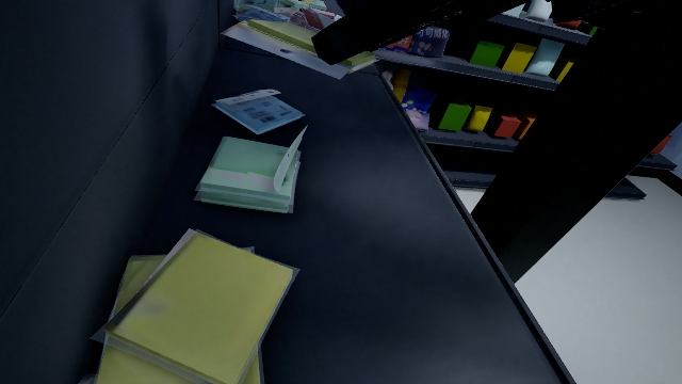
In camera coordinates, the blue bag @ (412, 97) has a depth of 173 centimetres.
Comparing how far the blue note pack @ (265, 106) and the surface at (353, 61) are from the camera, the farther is the blue note pack @ (265, 106).
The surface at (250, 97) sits 40 centimetres from the camera.
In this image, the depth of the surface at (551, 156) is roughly 67 centimetres.
